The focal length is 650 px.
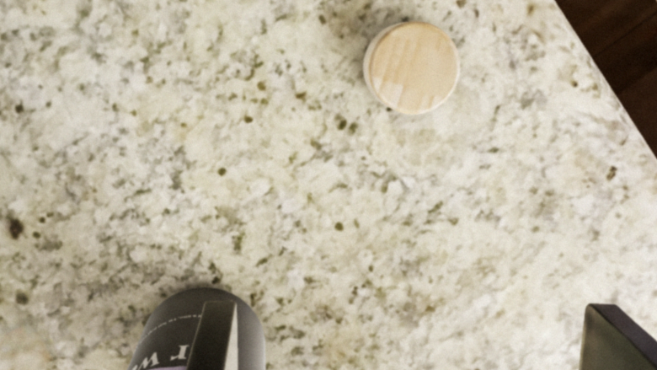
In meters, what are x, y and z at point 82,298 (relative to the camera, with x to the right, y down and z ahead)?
(-0.143, 0.066, 0.379)

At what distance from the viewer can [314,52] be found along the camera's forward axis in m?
0.362

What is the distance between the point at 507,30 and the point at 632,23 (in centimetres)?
109.9

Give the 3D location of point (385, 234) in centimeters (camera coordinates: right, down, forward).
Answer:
(3.3, 2.9, 38.9)

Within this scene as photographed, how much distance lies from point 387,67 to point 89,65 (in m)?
0.162

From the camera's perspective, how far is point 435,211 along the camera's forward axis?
0.389 metres

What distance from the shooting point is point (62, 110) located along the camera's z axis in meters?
0.355

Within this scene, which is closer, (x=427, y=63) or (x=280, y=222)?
(x=427, y=63)

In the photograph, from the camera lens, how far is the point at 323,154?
0.375 meters

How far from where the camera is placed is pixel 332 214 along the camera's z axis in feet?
1.258

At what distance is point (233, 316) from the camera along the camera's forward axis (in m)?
0.146

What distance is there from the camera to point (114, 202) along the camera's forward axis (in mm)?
369

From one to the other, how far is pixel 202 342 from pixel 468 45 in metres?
0.282

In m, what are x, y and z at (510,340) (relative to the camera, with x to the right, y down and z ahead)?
(0.111, 0.095, 0.412)

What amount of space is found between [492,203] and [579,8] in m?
1.056

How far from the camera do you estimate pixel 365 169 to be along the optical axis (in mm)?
380

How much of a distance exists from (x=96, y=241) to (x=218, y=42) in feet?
0.439

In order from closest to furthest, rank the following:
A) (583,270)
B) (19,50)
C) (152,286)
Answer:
(19,50)
(152,286)
(583,270)

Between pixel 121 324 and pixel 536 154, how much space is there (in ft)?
0.863

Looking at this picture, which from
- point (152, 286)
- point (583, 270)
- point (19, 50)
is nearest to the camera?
point (19, 50)

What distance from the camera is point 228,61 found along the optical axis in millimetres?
359
